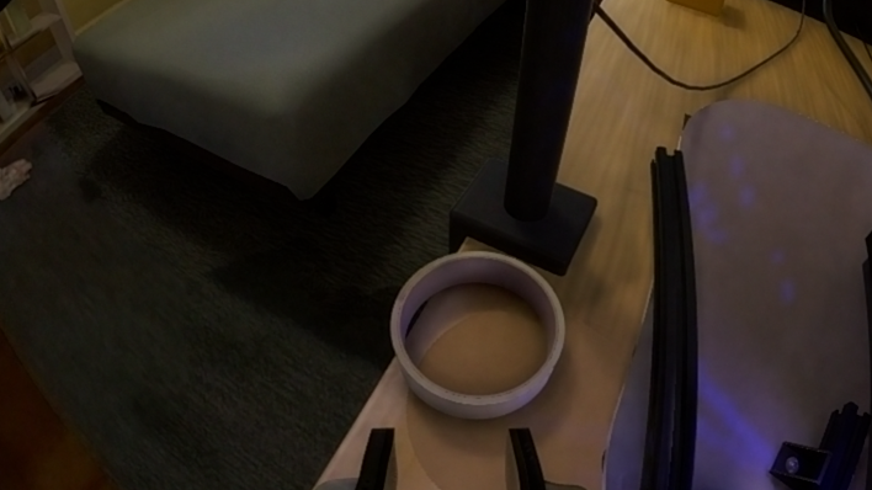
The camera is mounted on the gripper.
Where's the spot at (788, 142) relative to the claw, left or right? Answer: It's right for the spot at (788, 142).
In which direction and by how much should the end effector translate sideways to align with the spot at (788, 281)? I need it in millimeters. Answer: Close to 221 millimeters to the right.
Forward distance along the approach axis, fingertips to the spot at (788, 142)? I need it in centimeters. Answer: That'd be 21.5 centimeters.
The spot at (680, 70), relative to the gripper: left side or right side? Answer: Hmm, right.
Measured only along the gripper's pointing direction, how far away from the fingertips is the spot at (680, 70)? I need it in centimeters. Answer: 29.9 centimeters from the fingertips.
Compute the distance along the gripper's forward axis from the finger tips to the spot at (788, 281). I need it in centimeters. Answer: I'd say 11.5 centimeters.
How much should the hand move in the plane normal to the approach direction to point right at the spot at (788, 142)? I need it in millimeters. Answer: Shift 301 millimeters to the right and 123 millimeters up.
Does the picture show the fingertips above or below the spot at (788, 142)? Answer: In the picture, the fingertips are below the spot at (788, 142).
